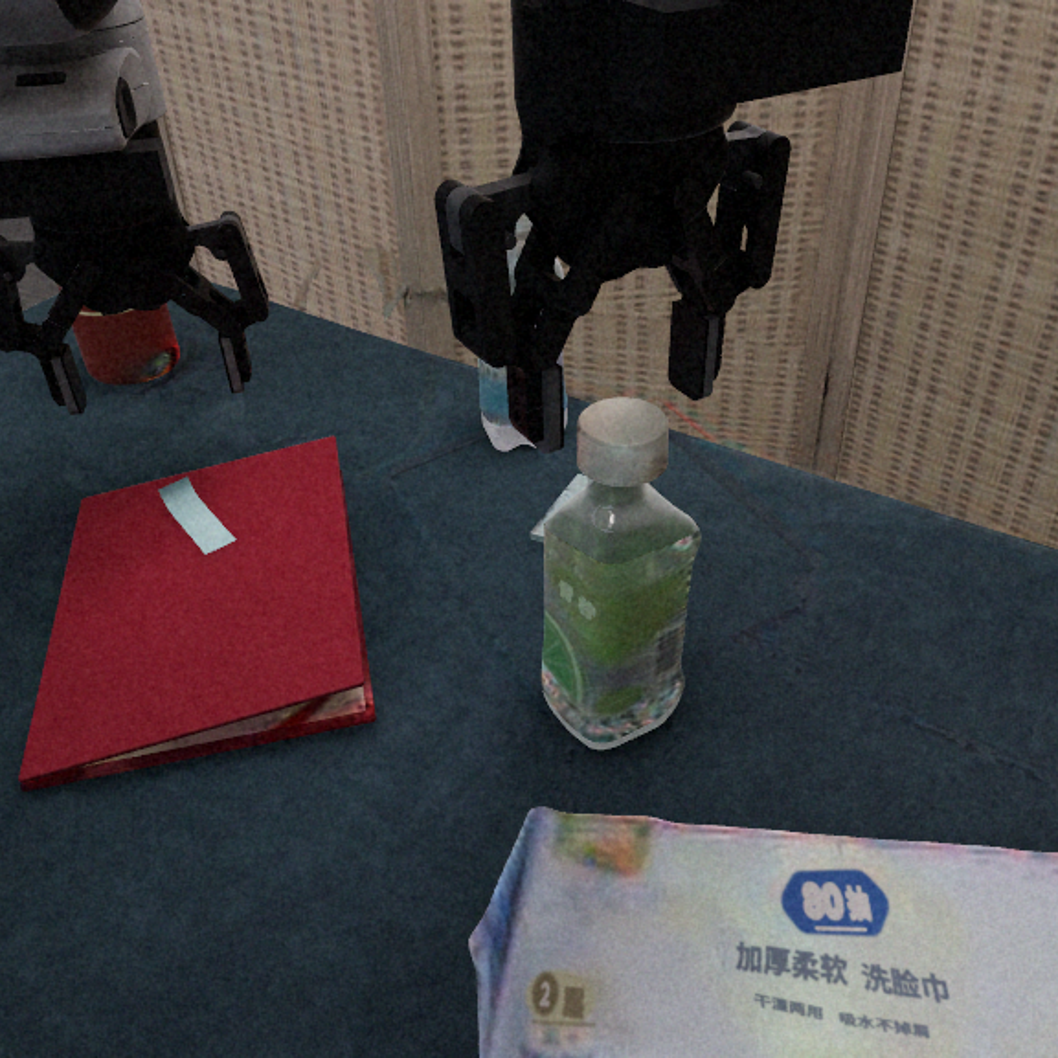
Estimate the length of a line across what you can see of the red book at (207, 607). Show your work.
True span ≈ 16.1 cm
Edges: (49, 639), (356, 578)
Span in the image = sqrt((356 - 49)^2 + (639 - 578)^2) = 313 px
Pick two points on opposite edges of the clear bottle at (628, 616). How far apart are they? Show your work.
True span ≈ 6.6 cm
Edges: (544, 609), (684, 622)
Span in the image = sqrt((684 - 544)^2 + (622 - 609)^2) = 141 px
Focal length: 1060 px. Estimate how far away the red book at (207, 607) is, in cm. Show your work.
Depth = focal length * true span / span in the image = 1060 * 16.1 / 313 = 54.5 cm
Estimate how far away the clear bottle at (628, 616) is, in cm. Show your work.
Depth = focal length * true span / span in the image = 1060 * 6.6 / 141 = 49.6 cm
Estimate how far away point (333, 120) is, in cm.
116.5
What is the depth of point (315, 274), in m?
1.332
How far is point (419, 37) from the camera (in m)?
1.040
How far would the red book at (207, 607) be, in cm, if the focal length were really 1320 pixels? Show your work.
Depth = focal length * true span / span in the image = 1320 * 16.1 / 313 = 67.9 cm
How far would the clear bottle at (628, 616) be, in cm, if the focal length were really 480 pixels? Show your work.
Depth = focal length * true span / span in the image = 480 * 6.6 / 141 = 22.5 cm
